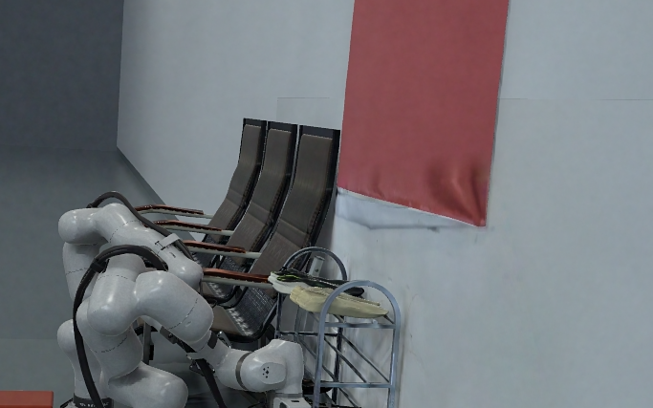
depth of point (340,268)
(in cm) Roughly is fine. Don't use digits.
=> three hundred fourteen centimetres
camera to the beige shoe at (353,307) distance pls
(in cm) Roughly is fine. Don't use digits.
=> two hundred sixty-six centimetres
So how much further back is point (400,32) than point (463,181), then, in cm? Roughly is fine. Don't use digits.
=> forty-nine centimetres
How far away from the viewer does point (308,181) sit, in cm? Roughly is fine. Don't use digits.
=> three hundred fifty-nine centimetres
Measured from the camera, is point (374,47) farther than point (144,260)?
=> no
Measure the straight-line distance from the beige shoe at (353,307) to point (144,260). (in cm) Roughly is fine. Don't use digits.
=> two hundred eleven centimetres
